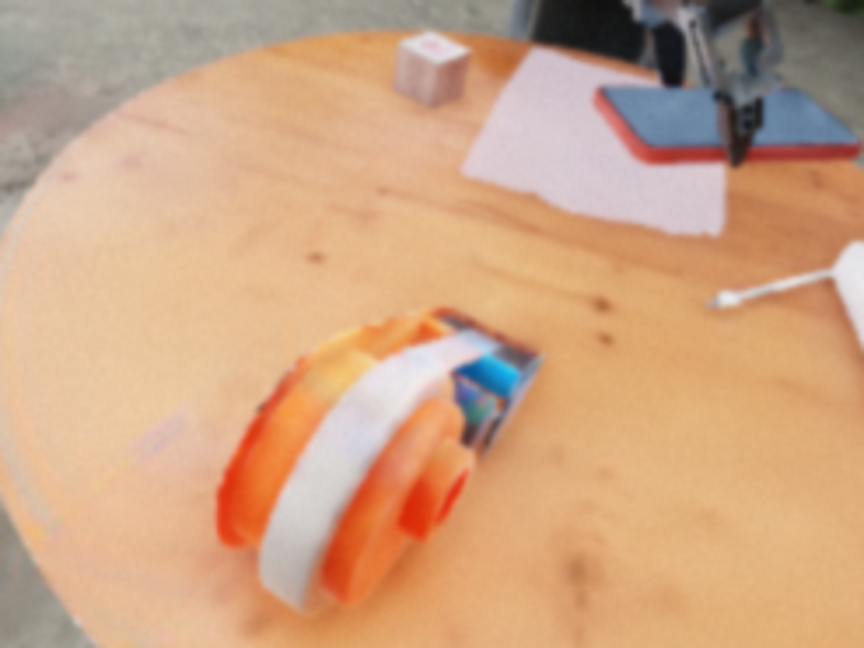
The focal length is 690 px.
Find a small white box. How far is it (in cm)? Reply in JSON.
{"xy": [425, 61], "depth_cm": 55.9}
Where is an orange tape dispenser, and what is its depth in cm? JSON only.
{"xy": [334, 422], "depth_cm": 21.9}
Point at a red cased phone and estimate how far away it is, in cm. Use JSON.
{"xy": [659, 134], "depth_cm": 41.2}
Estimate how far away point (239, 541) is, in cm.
25.6
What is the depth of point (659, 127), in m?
0.419
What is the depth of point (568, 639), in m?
0.275
